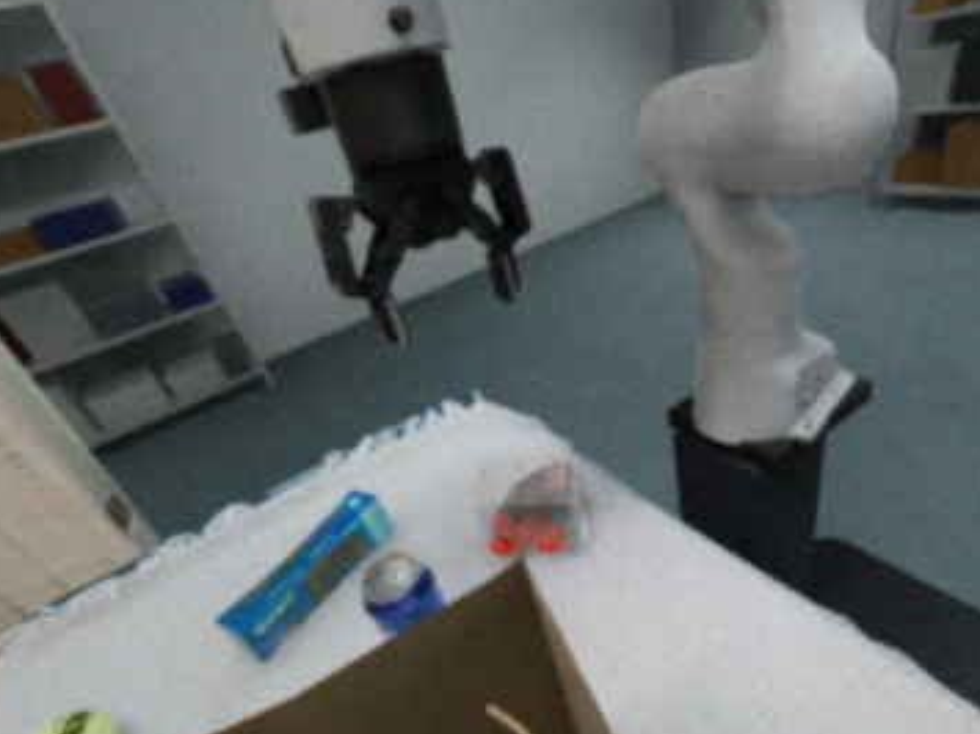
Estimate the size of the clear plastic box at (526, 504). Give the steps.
Physical size ≈ 13.5 cm
Endpoints: (472, 504), (590, 504)
Size in pixels = 590 - 472 = 118 px
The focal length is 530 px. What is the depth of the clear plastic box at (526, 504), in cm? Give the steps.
Depth = focal length · physical size / size in pixels = 530 · 13.5 / 118 = 60.6 cm
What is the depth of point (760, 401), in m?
0.626
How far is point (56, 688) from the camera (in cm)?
60.2
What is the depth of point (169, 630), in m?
0.639
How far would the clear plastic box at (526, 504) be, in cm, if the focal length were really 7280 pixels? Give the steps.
Depth = focal length · physical size / size in pixels = 7280 · 13.5 / 118 = 832.9 cm
